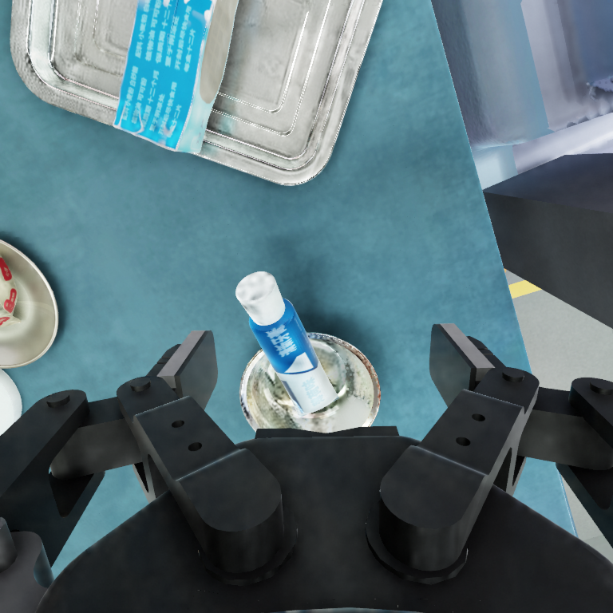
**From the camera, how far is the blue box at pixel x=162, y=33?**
roughly 24.4 cm

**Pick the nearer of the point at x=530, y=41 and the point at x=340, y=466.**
the point at x=340, y=466

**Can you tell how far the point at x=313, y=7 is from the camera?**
roughly 29.2 cm

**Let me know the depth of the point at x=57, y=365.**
roughly 40.4 cm

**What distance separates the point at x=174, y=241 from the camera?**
roughly 35.7 cm

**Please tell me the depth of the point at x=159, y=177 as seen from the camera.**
roughly 33.8 cm

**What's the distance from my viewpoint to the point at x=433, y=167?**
roughly 33.0 cm

